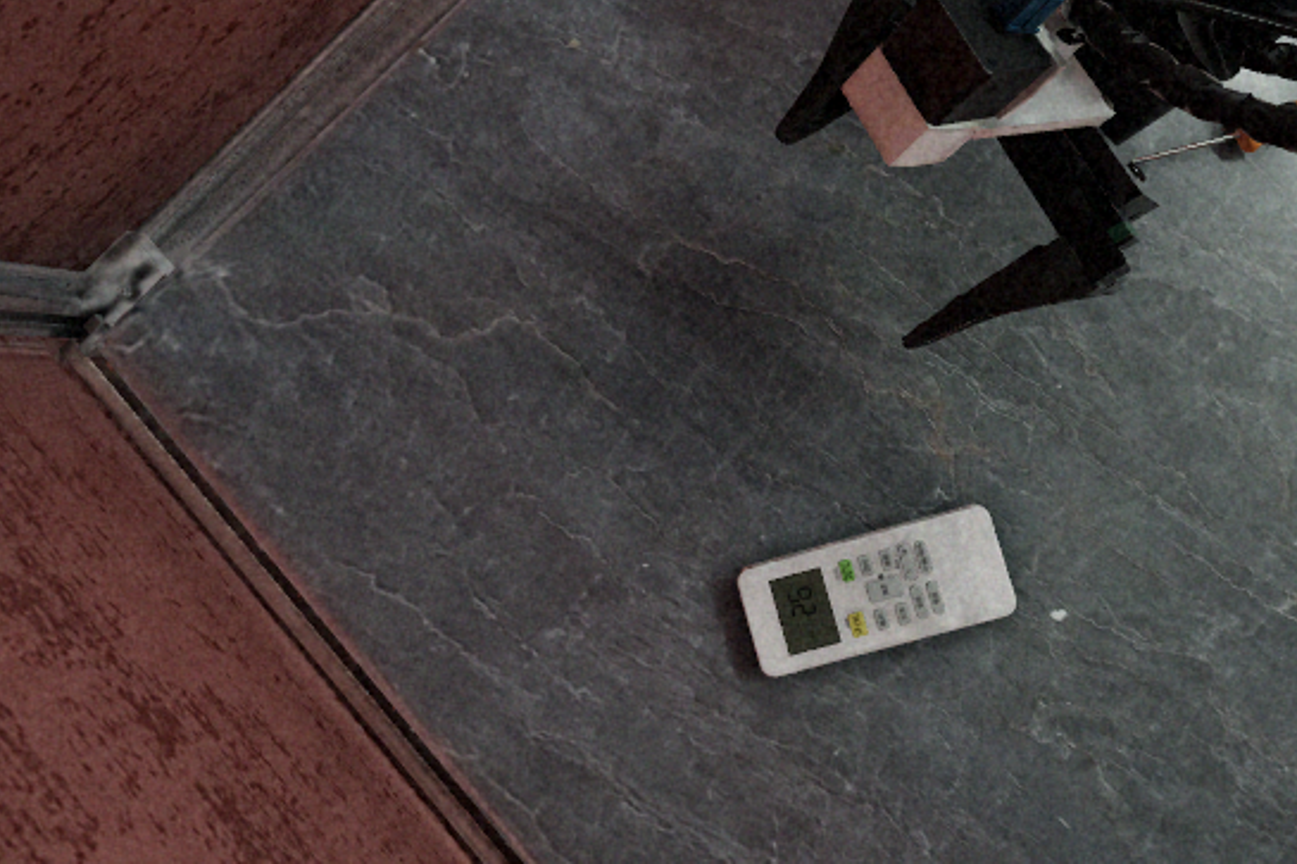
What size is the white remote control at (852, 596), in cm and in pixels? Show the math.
Real size ≈ 12.8 cm
Edges: (747, 624), (1002, 557)
Apparent size = sqrt((1002 - 747)^2 + (624 - 557)^2) = 264 px
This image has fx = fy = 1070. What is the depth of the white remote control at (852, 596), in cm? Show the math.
Distance = focal length * real size / apparent size = 1070 * 12.8 / 264 = 51.9 cm
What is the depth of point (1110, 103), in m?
0.343
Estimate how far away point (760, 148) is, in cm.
56.5
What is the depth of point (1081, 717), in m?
0.522
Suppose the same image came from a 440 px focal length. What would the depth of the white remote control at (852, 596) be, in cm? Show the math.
Distance = focal length * real size / apparent size = 440 * 12.8 / 264 = 21.3 cm
